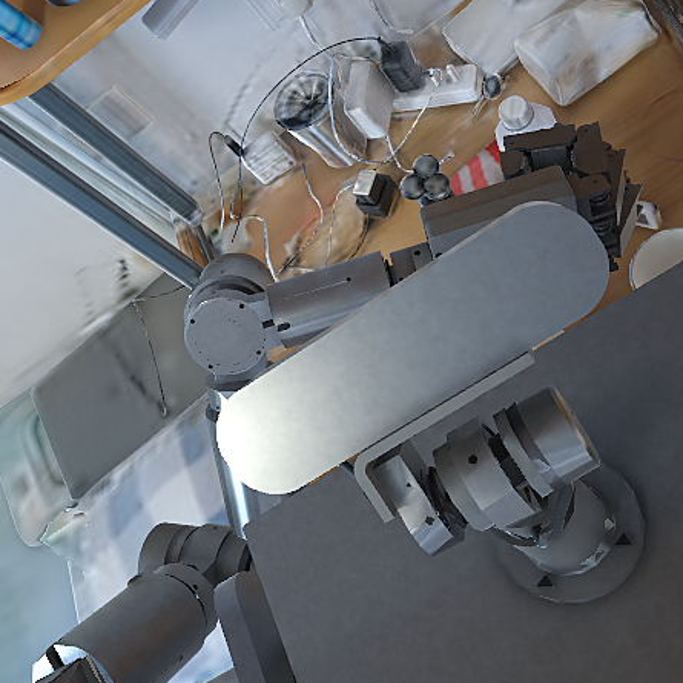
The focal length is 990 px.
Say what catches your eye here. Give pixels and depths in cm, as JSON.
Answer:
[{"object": "white package", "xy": [600, 34], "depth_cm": 112.2}]

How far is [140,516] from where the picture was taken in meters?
1.329

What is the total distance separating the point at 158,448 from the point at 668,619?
3.309 feet

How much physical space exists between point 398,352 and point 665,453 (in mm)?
175

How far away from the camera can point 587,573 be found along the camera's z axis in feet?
1.482

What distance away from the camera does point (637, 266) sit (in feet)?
3.265

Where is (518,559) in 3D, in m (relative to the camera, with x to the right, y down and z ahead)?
(0.081, 0.101, 0.467)

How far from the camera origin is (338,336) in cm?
35.3

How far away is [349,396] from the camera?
35.6cm

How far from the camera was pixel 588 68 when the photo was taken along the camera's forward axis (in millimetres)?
1152

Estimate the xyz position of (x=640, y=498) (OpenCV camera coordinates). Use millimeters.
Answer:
(135, 71, 459)

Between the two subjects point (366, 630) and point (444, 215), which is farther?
point (444, 215)

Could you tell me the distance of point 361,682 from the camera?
48.7 cm

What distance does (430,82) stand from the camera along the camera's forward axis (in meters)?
1.244

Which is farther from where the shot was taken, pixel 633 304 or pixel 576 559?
pixel 633 304

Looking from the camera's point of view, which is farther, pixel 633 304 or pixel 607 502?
pixel 633 304

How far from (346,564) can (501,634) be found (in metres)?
0.087

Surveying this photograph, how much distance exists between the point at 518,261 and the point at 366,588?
227 millimetres
